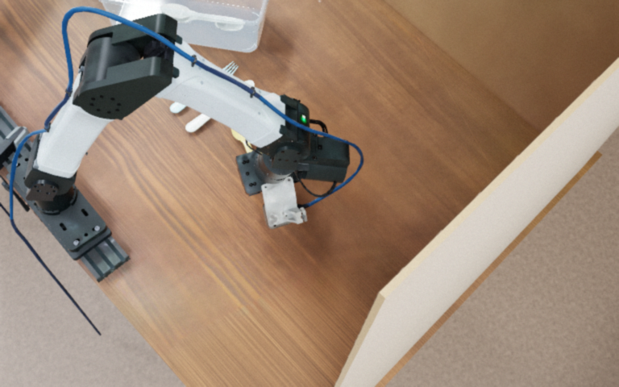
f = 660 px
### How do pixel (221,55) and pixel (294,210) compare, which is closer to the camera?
Pixel (294,210).

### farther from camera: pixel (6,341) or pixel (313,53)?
Pixel (6,341).

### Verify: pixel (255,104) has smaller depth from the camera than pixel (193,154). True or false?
True.

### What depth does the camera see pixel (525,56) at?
45.8 inches.

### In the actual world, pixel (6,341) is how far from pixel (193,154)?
36.9 inches.

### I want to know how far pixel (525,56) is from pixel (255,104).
22.6 inches.

